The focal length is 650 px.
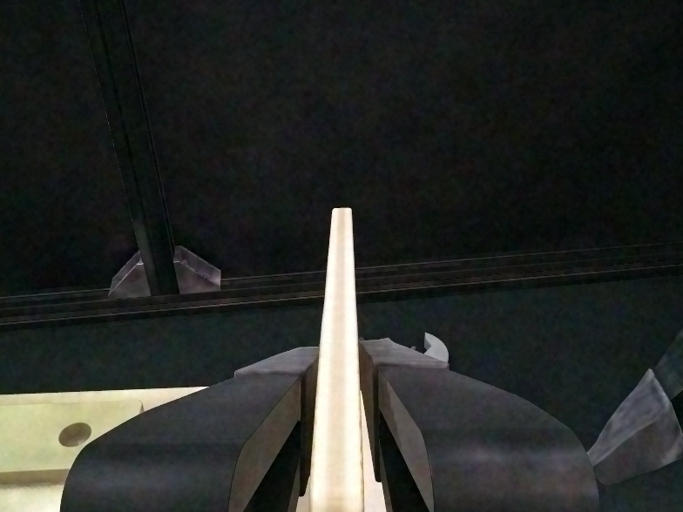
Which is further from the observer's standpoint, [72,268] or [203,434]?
[72,268]

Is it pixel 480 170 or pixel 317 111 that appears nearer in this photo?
pixel 317 111

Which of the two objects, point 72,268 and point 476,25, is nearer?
point 476,25

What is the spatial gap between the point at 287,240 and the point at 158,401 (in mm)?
243

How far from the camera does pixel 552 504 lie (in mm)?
75

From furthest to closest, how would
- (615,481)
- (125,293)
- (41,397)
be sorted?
(125,293) > (41,397) > (615,481)

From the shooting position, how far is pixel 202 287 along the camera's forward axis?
0.454m

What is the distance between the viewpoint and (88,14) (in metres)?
0.344

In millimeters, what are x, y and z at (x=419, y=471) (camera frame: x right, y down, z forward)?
(10, 28, 84)

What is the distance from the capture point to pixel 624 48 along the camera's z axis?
1.354 ft

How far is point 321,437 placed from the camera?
8.7 centimetres

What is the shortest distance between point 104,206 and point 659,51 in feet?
1.225

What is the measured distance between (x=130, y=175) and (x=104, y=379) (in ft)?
0.428

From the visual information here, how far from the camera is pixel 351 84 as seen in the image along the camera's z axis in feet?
1.328

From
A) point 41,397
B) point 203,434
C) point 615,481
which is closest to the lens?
point 203,434

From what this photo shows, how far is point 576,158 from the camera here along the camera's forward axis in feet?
1.494

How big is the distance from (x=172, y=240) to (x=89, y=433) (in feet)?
0.790

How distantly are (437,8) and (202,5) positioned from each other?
13.4 centimetres

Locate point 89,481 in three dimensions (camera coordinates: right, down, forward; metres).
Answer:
(-0.030, 0.027, 0.077)

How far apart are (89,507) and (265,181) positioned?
1.211 feet

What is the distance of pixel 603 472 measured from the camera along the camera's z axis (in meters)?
0.169

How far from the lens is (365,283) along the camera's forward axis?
470mm

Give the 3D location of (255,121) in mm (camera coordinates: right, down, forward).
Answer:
(-53, -84, 411)
